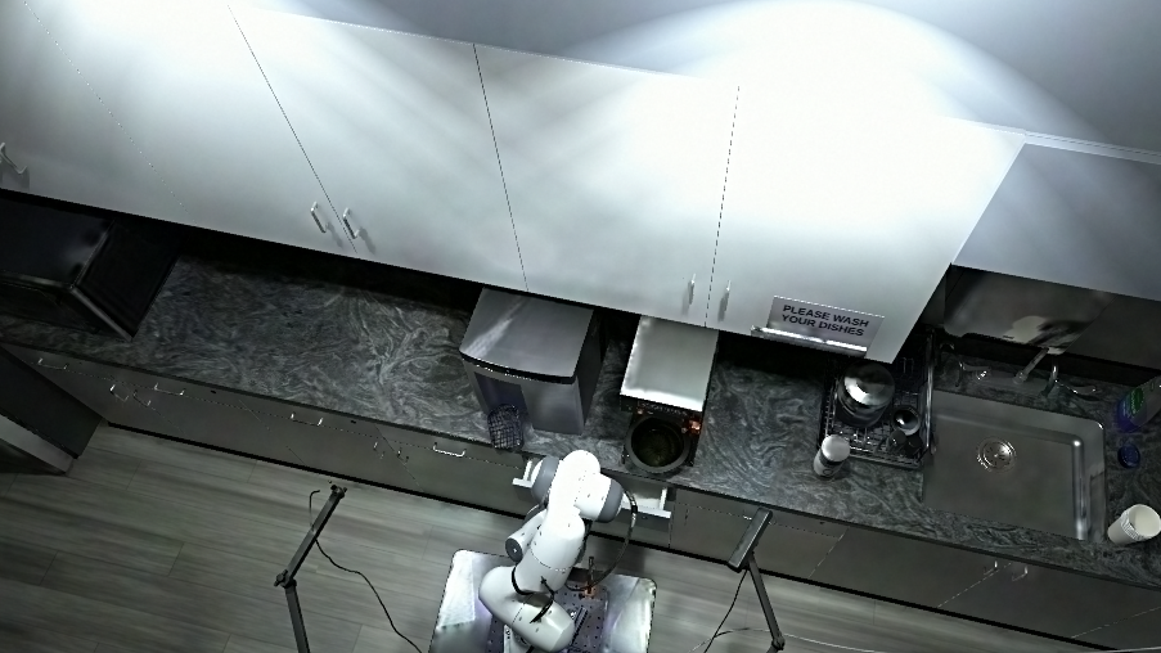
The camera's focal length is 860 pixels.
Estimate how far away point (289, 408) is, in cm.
273.9
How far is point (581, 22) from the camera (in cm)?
144.7
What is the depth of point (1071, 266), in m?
1.68
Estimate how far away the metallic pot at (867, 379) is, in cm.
259.2
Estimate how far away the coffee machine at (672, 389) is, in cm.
225.4
